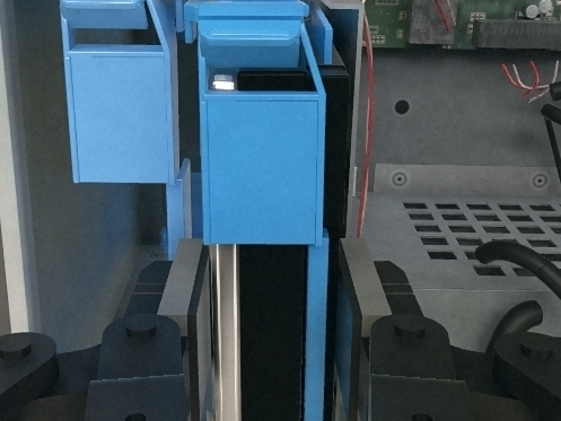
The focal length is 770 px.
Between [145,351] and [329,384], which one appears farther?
[329,384]

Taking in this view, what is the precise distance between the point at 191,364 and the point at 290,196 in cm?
3.3

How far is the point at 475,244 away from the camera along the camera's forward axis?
27.8cm

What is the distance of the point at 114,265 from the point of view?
0.268m

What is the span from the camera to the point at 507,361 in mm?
113

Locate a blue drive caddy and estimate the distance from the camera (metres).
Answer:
(288, 326), 0.143 metres

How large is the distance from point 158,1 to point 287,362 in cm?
7.5

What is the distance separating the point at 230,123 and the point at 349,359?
4.5 cm

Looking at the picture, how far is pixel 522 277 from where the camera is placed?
24.5cm

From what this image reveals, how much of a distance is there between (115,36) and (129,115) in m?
0.121

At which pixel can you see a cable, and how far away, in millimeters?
[559,284], 209 millimeters

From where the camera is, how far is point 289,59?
12.3 cm

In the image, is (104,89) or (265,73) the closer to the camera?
(265,73)

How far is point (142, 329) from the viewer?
11.7cm

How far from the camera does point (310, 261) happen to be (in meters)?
0.138

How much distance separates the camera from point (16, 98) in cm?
14.9

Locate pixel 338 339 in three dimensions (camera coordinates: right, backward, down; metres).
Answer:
(0.011, -0.150, 0.025)

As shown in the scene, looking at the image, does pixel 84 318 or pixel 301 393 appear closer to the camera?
pixel 301 393

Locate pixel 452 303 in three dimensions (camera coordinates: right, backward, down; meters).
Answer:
(0.053, -0.237, 0.028)
